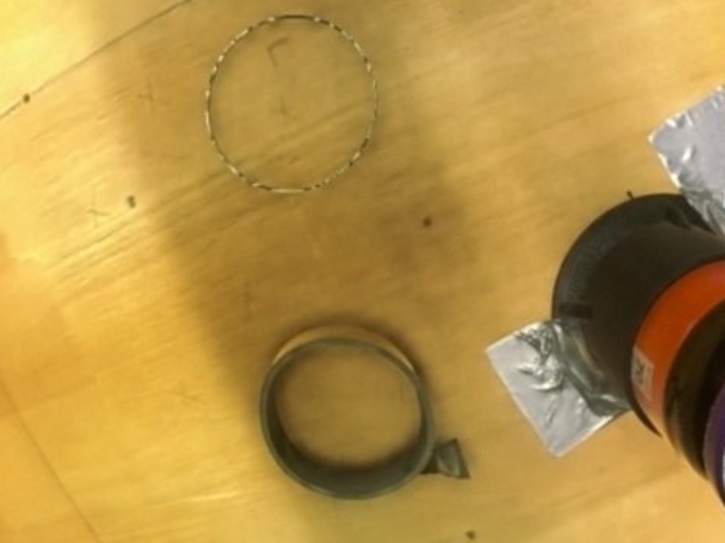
Looking at this photo, what's the depth of the surface at column 153, row 494? Answer: 31.1 cm
Where along the depth axis is the black jar holder at column 594, row 295, counting from the camera? Answer: 23.2 cm
Taking the surface at column 417, row 105 as the closer one, how much farther is the surface at column 347, row 534? Answer: 5.3 cm
How much distance separates the camera from the tape roll at column 397, row 477? Answer: 26.7 cm
